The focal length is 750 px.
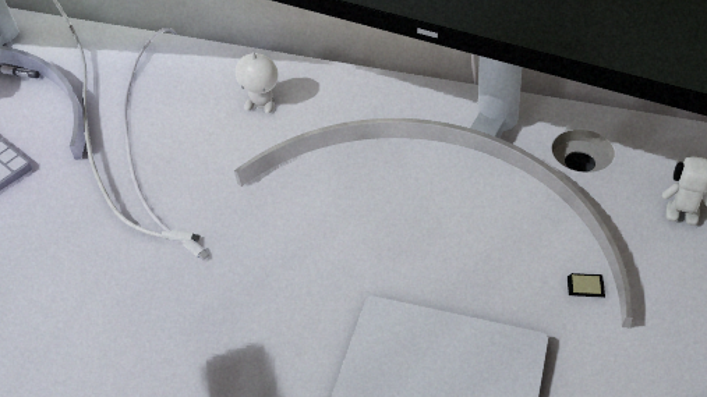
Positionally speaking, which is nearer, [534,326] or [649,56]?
[649,56]

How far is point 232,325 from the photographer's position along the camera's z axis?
678 millimetres

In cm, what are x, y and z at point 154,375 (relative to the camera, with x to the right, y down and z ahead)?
(-16.8, 14.9, 65.1)

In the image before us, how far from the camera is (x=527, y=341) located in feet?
2.055

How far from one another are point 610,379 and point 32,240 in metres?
0.560

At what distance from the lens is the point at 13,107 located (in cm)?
91.2

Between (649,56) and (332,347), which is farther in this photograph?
(332,347)

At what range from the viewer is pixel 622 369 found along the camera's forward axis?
0.615 metres

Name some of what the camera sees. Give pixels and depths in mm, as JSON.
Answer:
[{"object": "desk toy", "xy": [688, 176], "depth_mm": 665}, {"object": "flat trackpad", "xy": [463, 376], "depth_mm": 613}, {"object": "white figurine", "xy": [262, 80], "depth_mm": 836}, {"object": "pen", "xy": [17, 73], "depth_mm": 945}]

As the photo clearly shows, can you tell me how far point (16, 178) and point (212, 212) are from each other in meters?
0.227

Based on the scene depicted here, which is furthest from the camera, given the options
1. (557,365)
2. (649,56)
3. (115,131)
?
(115,131)

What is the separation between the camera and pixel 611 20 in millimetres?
523

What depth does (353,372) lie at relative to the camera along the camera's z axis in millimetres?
625

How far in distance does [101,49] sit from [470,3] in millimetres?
580

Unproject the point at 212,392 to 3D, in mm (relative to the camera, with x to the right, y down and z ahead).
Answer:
(-116, 160, 635)

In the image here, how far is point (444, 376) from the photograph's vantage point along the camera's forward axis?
61.4 cm

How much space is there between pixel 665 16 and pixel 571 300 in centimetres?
27.1

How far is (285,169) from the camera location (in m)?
0.805
